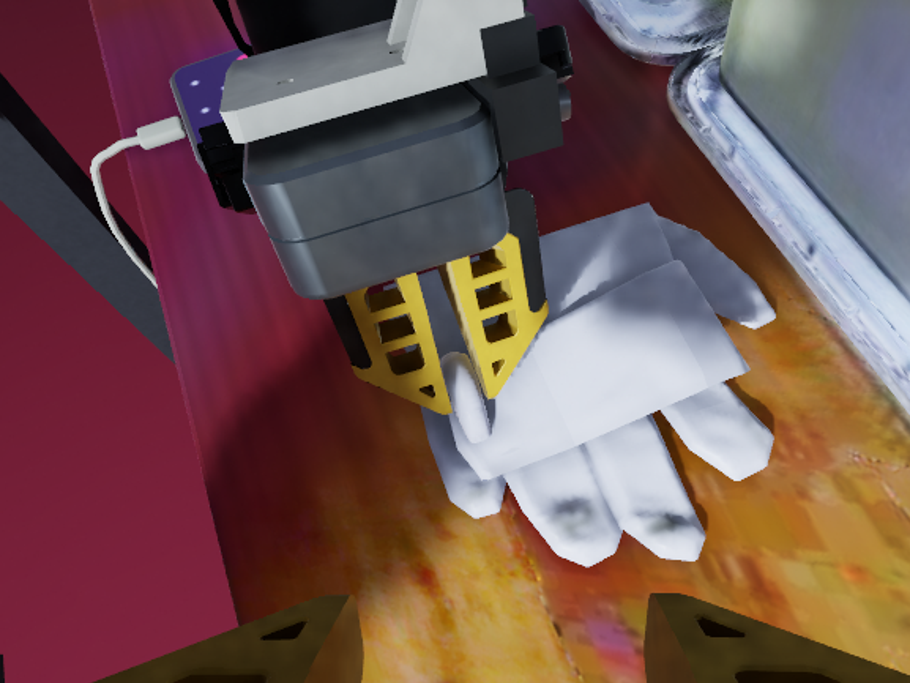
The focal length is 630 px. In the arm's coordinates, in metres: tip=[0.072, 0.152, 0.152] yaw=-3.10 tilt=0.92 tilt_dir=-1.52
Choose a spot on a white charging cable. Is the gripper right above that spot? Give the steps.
White charging cable: at (155, 134)
Where the gripper would land: (508, 650)
Gap right in the picture ≈ -0.162 m
Gap up in the picture ≈ 0.220 m
Picture right, in the arm's axes = (cos(yaw), sin(yaw)) = (cos(-3.10), sin(-3.10)) = (-0.999, -0.042)
Picture up, in the arm's axes = (-sin(yaw), cos(yaw)) = (0.042, -0.999)
Move = gap right × picture right + gap up × picture up = -0.162 × (-0.999, -0.042) + 0.220 × (0.042, -0.999) = (0.171, -0.213) m
Goal = tip + move = (0.072, 0.152) + (0.171, -0.213) = (0.243, -0.061) m
Length of the move = √(0.171² + (-0.213)²) = 0.273 m
Lined up (within 0.02 m)? 0.273 ≥ 0.02, so no
